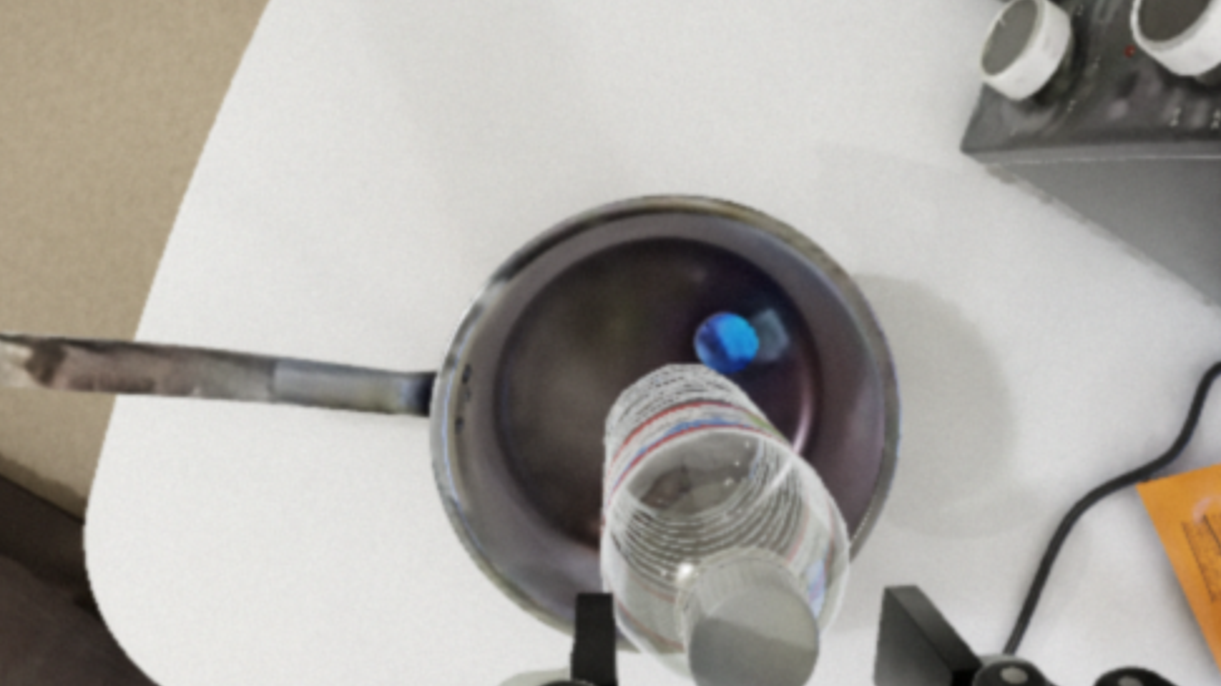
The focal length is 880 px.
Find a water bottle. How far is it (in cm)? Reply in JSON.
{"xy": [679, 486], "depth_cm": 19.5}
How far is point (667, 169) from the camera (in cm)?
33.5
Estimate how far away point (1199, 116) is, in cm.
18.1
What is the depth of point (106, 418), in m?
1.130
